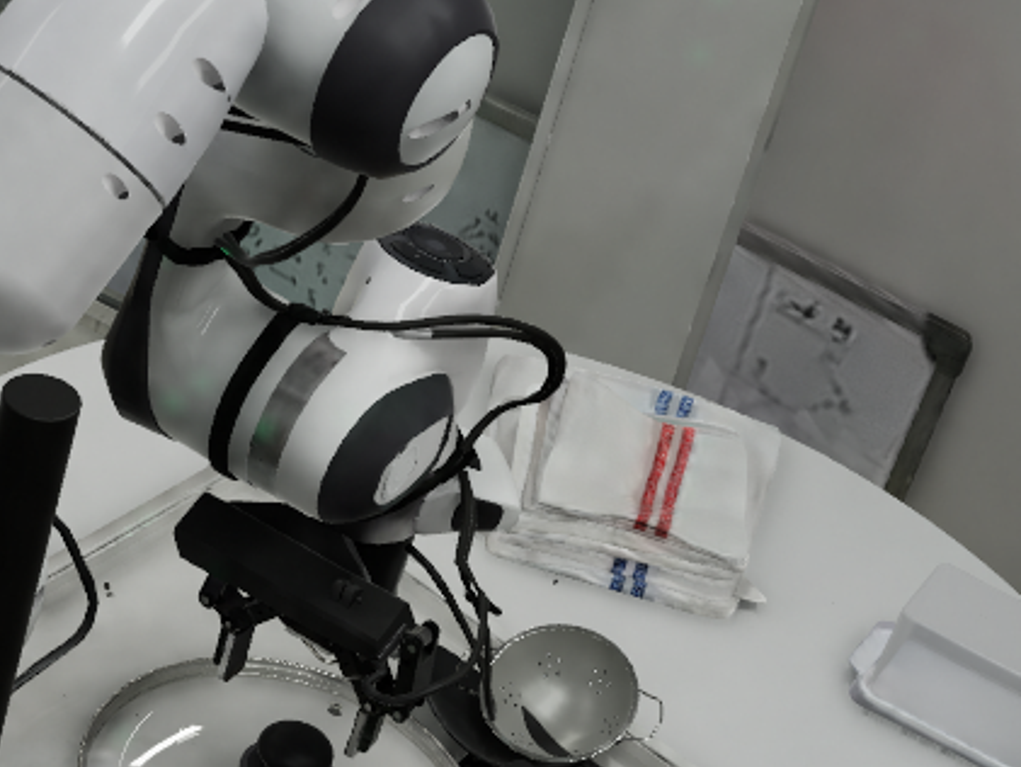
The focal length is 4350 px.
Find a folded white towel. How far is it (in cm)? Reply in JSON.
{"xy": [711, 603], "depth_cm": 285.7}
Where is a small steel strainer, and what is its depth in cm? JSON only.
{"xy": [580, 731], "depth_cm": 271.2}
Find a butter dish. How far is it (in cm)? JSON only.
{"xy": [900, 717], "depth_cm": 280.6}
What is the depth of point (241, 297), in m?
2.330
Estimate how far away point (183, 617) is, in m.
2.736
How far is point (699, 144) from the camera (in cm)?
333.9
